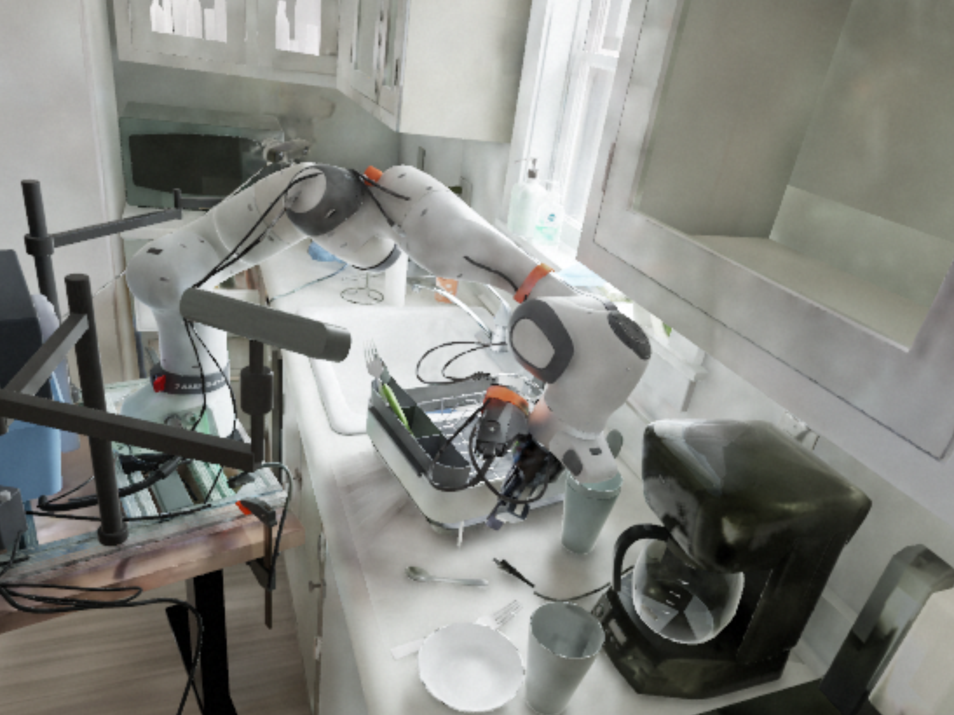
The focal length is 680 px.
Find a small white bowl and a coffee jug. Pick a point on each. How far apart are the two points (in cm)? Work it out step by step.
Small white bowl: at (483, 661), depth: about 89.7 cm
Coffee jug: at (712, 597), depth: about 85.6 cm
Gap across the image: about 30.6 cm
Depth gap = 89.7 - 85.6 = 4.1 cm
Straight-line distance = sqrt(gap across the image^2 + depth gap^2) = sqrt(30.6^2 + 4.1^2) = 30.9 cm
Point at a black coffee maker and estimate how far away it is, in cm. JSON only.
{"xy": [742, 490], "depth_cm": 76.9}
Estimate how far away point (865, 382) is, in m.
0.555
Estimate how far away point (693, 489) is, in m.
0.775
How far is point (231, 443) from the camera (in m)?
0.633
